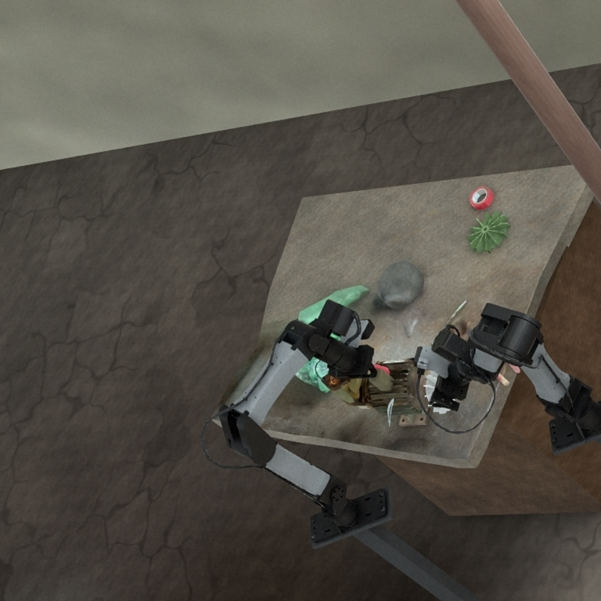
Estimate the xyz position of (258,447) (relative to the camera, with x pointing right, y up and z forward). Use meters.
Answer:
(-0.088, -0.307, 4.103)

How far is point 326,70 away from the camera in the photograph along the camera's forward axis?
6024 millimetres

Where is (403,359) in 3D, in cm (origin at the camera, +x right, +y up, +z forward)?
(23.1, -13.2, 439.0)

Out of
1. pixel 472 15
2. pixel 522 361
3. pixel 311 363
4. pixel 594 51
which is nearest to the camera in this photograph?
pixel 472 15

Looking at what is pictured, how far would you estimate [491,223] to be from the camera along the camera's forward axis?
180.76 inches

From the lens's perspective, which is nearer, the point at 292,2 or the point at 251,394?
the point at 251,394

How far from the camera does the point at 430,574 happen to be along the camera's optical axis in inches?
180.36

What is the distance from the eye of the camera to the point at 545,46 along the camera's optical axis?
562.7cm

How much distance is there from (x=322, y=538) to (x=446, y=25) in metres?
1.865

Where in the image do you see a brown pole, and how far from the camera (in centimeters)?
(504, 52), 333.9 centimeters

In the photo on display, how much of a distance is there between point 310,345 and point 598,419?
622 millimetres

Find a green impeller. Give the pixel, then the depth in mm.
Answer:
(488,230), 4574 mm

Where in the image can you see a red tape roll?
[490, 196]

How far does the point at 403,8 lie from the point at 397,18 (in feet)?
0.182

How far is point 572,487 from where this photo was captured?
186.47 inches

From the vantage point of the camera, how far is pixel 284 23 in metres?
5.859

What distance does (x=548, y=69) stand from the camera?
572.2 cm

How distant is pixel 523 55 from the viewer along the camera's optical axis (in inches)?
132.13

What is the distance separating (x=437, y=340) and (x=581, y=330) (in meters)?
0.519

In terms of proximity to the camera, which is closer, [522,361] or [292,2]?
[522,361]
